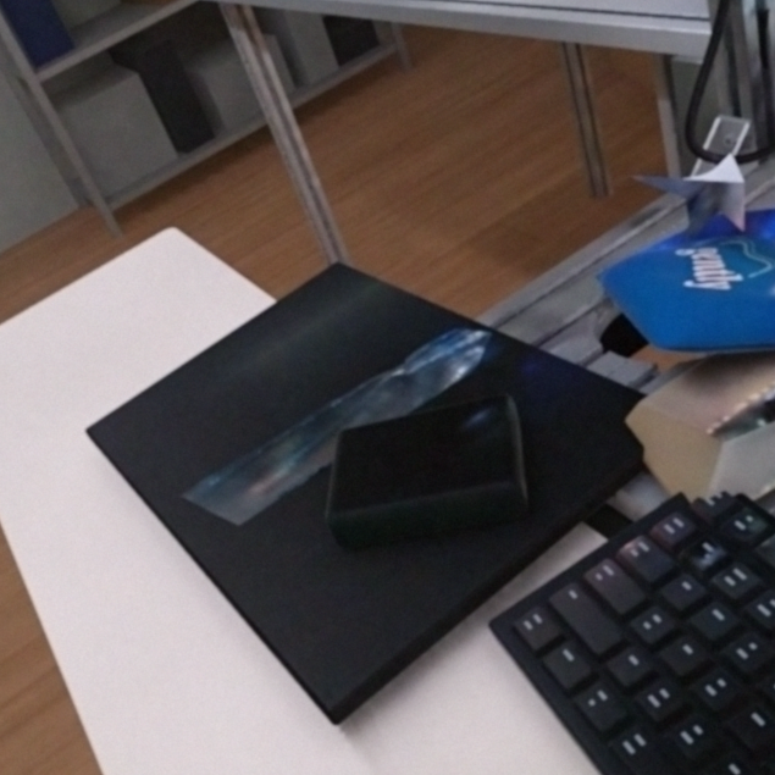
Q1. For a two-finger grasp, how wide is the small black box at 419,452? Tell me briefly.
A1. It measures about 10.0 centimeters.

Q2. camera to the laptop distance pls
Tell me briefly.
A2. It's about 44.0 centimeters away.

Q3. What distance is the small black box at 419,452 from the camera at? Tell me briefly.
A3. 47.7 centimeters, roughly.

